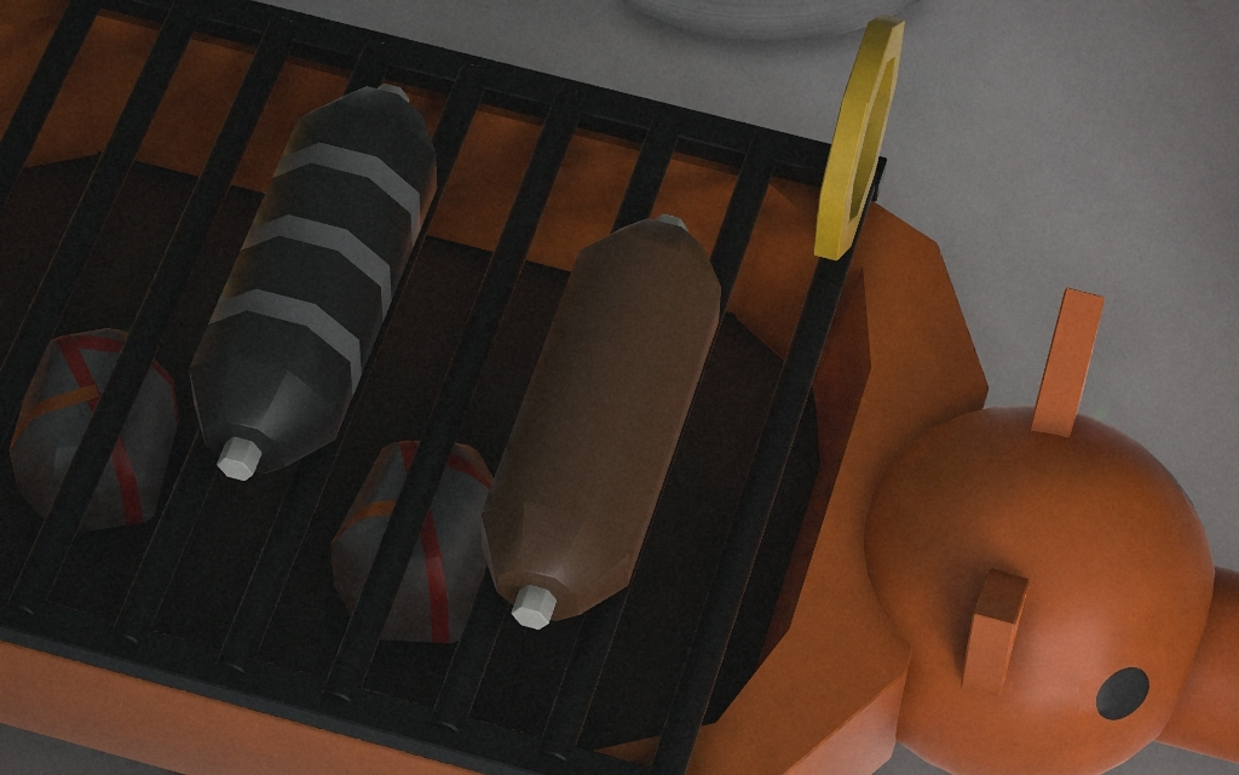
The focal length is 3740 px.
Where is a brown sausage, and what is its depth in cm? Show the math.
Pixel: (594, 402)
Endpoints: (525, 395), (674, 447)
Size in pixels = sqrt((674 - 525)**2 + (447 - 395)**2) = 158 px
True size ~ 2.3 cm
Depth = focal length * true size / size in pixels = 3740 * 2.3 / 158 = 54.4 cm
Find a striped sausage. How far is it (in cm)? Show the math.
Pixel: (366, 219)
Endpoints: (239, 252), (386, 311)
Size in pixels = sqrt((386 - 239)**2 + (311 - 252)**2) = 158 px
True size ~ 2.4 cm
Depth = focal length * true size / size in pixels = 3740 * 2.4 / 158 = 56.8 cm
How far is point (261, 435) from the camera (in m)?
0.537
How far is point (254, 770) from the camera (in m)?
0.550
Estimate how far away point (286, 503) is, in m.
0.547
